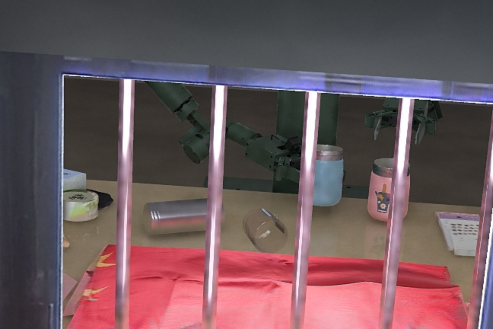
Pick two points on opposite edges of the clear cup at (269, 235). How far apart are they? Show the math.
Actual size: about 10.1 cm
Edge pixels: (247, 213), (282, 248)
Size in pixels = sqrt((282 - 247)^2 + (248 - 213)^2) = 49 px
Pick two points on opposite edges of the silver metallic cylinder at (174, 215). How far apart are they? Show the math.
Actual size: about 6.2 cm
Edge pixels: (174, 200), (176, 232)
Size in pixels = sqrt((176 - 174)^2 + (232 - 200)^2) = 32 px
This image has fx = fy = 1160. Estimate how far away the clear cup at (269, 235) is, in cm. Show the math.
Distance from the camera = focal length * actual size / size in pixels = 1160 * 10.1 / 49 = 239.1 cm
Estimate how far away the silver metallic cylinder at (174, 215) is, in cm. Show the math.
Distance from the camera = focal length * actual size / size in pixels = 1160 * 6.2 / 32 = 224.8 cm
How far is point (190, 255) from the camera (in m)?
2.14
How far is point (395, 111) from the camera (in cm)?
253.0
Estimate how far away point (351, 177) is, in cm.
437.7
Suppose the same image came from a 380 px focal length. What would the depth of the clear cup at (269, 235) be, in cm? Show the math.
Distance from the camera = focal length * actual size / size in pixels = 380 * 10.1 / 49 = 78.3 cm
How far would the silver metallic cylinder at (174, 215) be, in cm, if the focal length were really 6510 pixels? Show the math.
Distance from the camera = focal length * actual size / size in pixels = 6510 * 6.2 / 32 = 1261.3 cm
